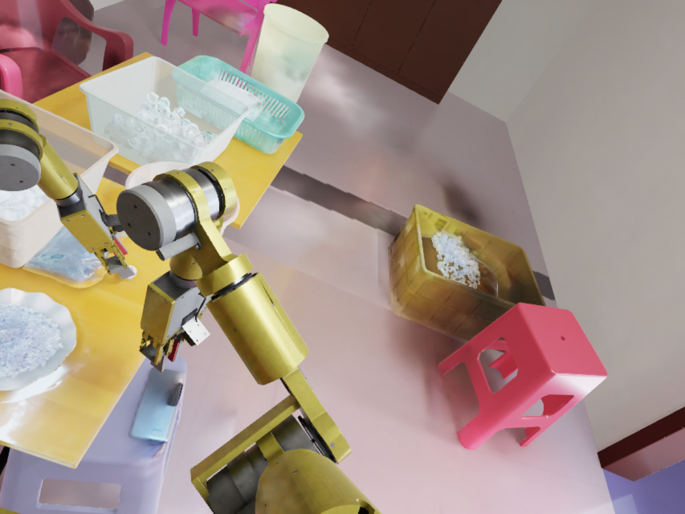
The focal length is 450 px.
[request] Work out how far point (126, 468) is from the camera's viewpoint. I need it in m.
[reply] 0.86 m.
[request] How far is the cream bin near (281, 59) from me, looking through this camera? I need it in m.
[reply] 2.39 m.
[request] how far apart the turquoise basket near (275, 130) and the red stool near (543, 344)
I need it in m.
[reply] 1.13 m.
